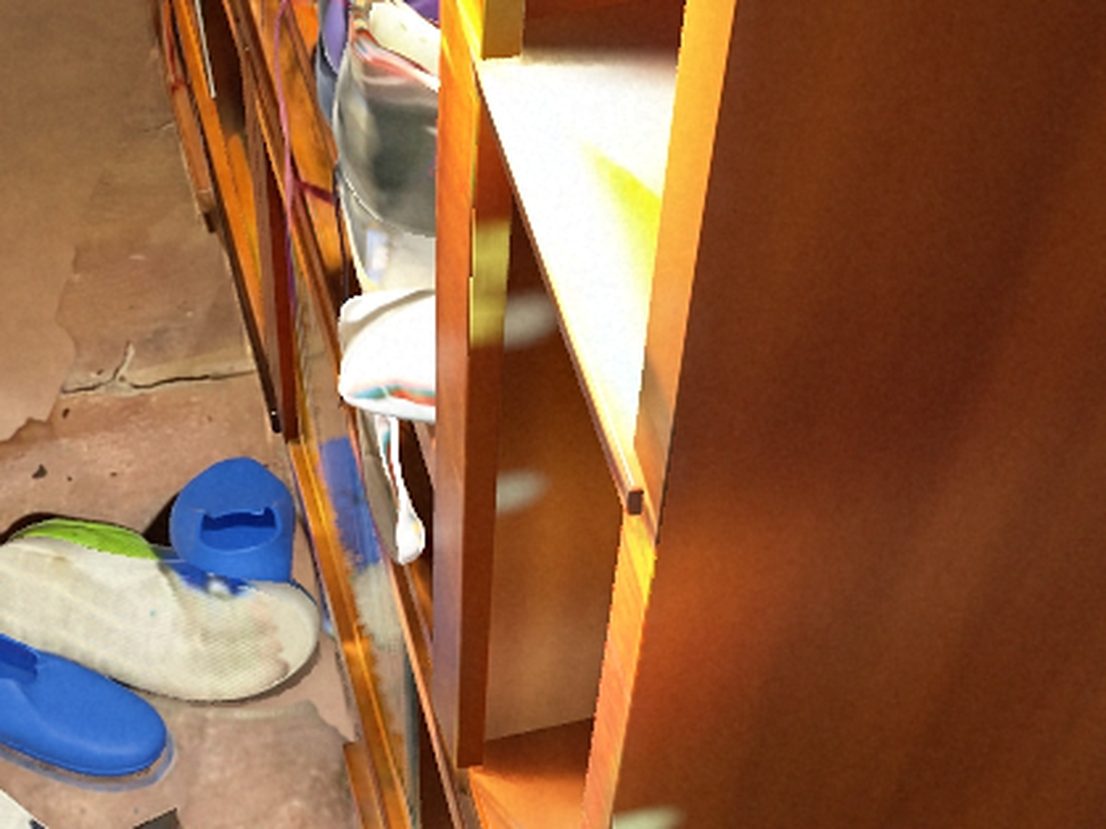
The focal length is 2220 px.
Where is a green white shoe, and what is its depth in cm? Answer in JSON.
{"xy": [106, 571], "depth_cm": 164.5}
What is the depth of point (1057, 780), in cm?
80.5
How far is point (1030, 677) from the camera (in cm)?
72.2
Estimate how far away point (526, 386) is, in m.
0.844
